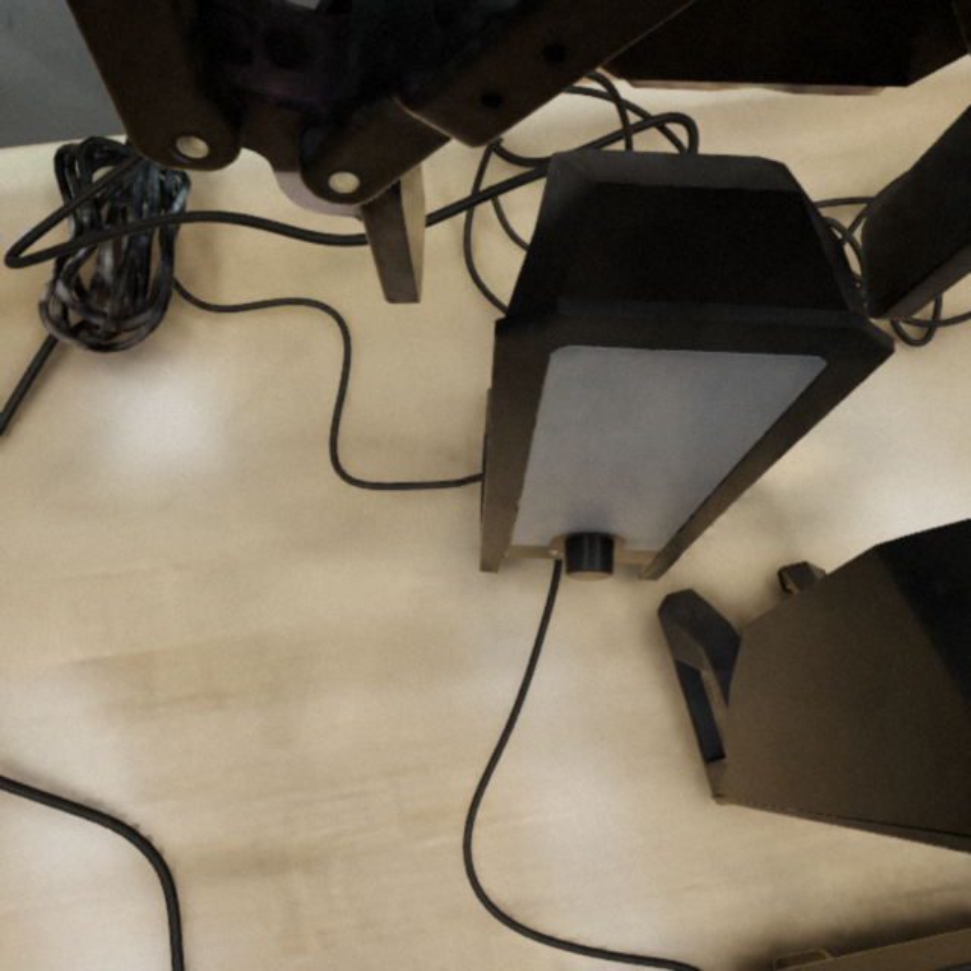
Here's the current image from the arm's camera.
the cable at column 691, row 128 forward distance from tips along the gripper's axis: 91 mm.
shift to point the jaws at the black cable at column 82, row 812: 159 mm left; 121 mm down.
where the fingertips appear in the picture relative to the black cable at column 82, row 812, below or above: Above.
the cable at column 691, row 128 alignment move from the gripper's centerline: 43 mm right; 111 mm up.
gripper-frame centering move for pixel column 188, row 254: 143 mm left; 80 mm up.
